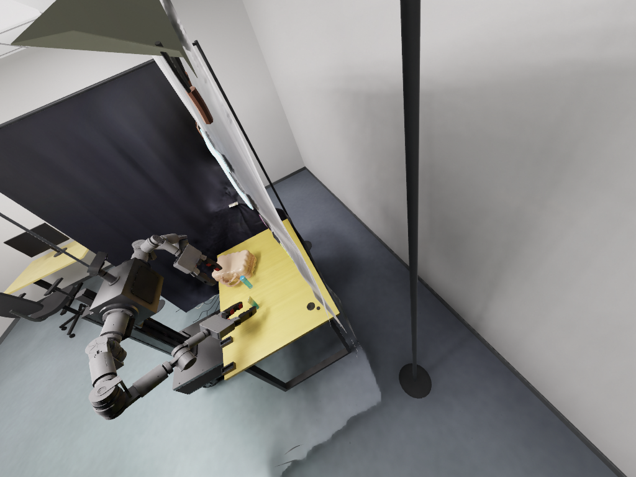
> What's the range from the camera to the spot at <50, 104>? Round it.
1.4 m
> Looking at this photo, what's the depth of the spot at <528, 49>? Round it.
0.6 m
> Range to the spot at <517, 379>? Round it.
1.4 m
> Need depth of the spot at <255, 439> from the camera. Round it.
1.6 m
> Estimate the camera's range to the spot at <166, 431>. Round it.
1.9 m
> Camera-to-spot at <385, 444> range? Round it.
1.4 m
> Tell me the distance between the camera and the spot at <351, 223>. Round it.
3.0 m
> What's the straight distance from the spot at <385, 444> over to the spot at <255, 439>? Round it.
1.0 m
